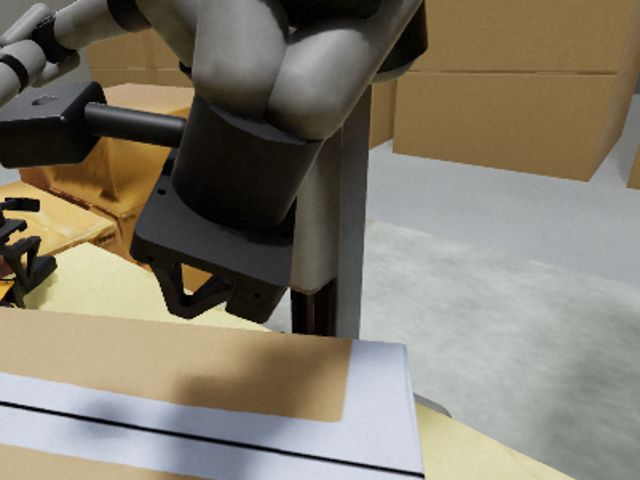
**Question:** From where this photo was taken, how far away is point (x=45, y=372), in inches? Format: JSON
**Answer:** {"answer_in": 14.5}

**Question:** what is distance of point (x=53, y=396) to the camera
[inches] Format: JSON
**Answer:** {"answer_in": 13.6}

**Question:** Camera-to-point (x=63, y=188) range, in inches? Format: JSON
**Answer:** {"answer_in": 52.8}

**Question:** Which is nearer in depth, point (x=94, y=388) or point (x=149, y=91)? Format: JSON
**Answer:** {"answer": "point (x=94, y=388)"}

**Question:** Find the depth of point (x=2, y=114). [inches] Format: JSON
**Answer:** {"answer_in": 6.9}

